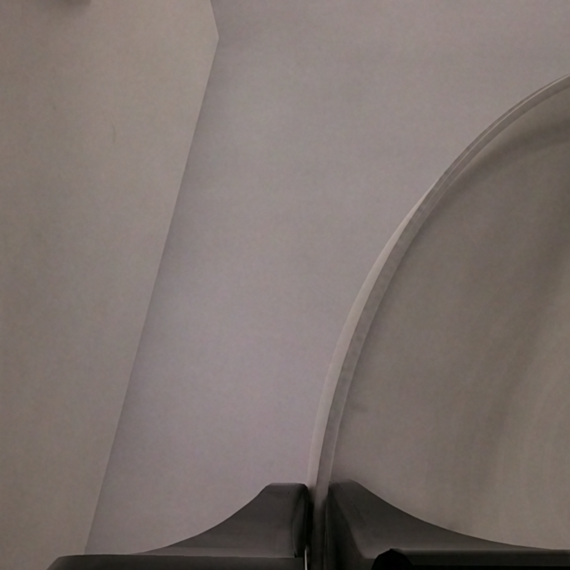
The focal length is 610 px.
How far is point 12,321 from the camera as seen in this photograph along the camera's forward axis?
0.290 meters

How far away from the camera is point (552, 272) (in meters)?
0.140

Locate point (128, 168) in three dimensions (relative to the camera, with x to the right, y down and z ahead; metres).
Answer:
(-0.109, -0.081, 0.422)

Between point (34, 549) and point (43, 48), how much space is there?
0.846 feet

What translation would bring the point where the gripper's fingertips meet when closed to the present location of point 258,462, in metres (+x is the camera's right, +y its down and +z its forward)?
(-0.022, 0.067, 0.273)

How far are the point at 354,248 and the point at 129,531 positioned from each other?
0.253m

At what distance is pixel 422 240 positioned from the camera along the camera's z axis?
12.5 cm

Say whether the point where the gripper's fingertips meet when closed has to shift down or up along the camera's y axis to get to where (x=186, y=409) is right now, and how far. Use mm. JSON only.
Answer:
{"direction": "down", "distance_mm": 39}

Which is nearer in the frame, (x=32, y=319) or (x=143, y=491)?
(x=32, y=319)

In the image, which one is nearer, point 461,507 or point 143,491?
point 461,507

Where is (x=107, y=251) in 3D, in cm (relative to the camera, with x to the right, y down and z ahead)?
(-11.4, -2.1, 39.1)

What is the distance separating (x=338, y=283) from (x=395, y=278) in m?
0.331

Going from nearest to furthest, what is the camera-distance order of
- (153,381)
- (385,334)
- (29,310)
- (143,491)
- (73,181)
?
(385,334)
(29,310)
(73,181)
(143,491)
(153,381)

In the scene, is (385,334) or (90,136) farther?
(90,136)

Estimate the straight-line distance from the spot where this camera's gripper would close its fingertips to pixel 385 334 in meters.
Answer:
0.040

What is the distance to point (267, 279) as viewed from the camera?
46.4 cm

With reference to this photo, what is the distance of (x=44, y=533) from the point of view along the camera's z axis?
0.319 m

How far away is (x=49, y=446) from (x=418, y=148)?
0.374m

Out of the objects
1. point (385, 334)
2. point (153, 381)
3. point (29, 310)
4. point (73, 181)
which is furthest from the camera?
point (153, 381)

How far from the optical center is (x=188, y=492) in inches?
14.83

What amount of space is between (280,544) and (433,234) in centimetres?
7.8

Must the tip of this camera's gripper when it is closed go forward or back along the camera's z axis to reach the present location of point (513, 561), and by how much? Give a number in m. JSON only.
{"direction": "back", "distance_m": 0.066}

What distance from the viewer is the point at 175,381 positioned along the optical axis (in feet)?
1.387

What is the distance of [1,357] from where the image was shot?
28.1 cm

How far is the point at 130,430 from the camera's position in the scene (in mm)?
406

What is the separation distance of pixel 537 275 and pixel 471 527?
58 millimetres

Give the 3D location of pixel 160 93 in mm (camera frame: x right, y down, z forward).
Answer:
(-99, -153, 483)
